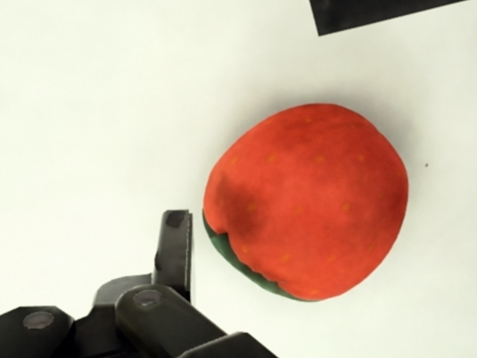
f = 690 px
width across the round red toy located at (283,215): 0.053m
